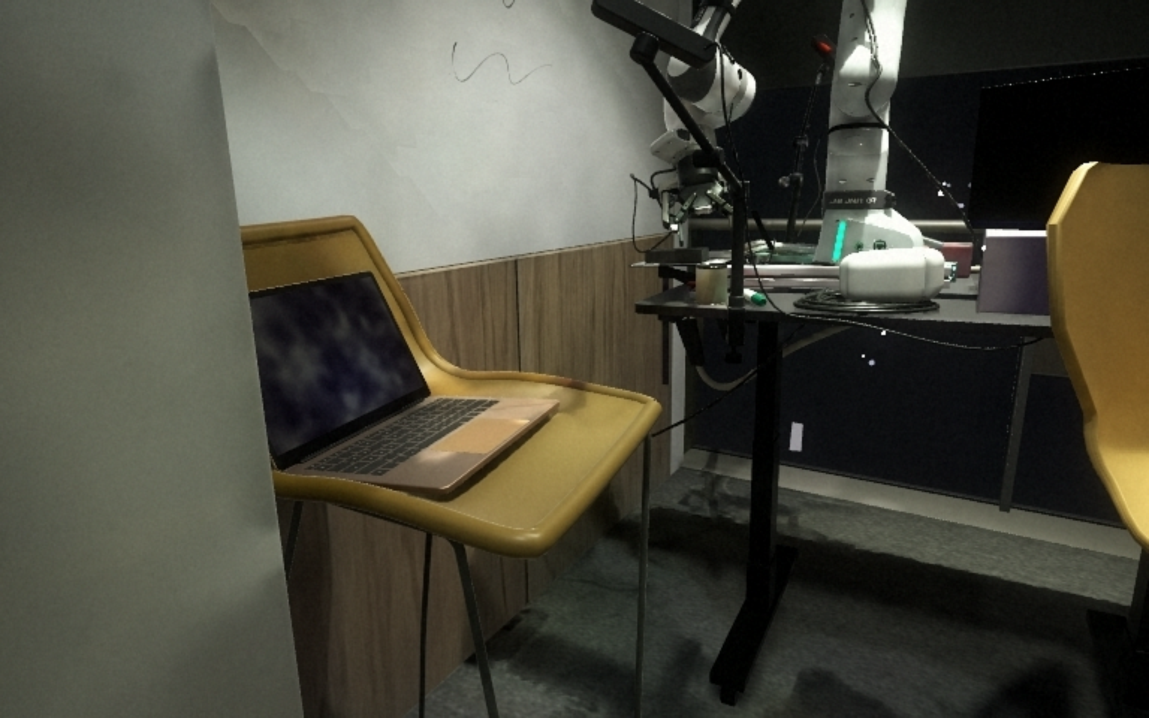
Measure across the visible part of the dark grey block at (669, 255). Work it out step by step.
Actual size ≈ 13.3 cm
Opposite edges: (644, 257), (708, 254)
Size in pixels = √((708 − 644)² + (257 − 254)²) = 64 px
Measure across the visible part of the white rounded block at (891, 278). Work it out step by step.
Actual size ≈ 8.4 cm
Opposite edges: (891, 250), (891, 301)
Size in pixels = 301 − 250 = 51 px
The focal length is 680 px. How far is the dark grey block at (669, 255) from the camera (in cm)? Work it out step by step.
Depth = focal length × actual size ÷ size in pixels = 680 × 13.3 ÷ 64 = 141.3 cm
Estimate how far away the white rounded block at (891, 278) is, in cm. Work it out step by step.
Depth = focal length × actual size ÷ size in pixels = 680 × 8.4 ÷ 51 = 112.0 cm
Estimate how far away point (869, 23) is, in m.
1.196
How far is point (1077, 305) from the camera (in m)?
0.601
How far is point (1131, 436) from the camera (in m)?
0.687
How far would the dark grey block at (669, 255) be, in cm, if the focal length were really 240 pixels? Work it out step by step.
Depth = focal length × actual size ÷ size in pixels = 240 × 13.3 ÷ 64 = 49.9 cm
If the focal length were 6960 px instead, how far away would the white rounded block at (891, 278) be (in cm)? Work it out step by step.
Depth = focal length × actual size ÷ size in pixels = 6960 × 8.4 ÷ 51 = 1146.4 cm
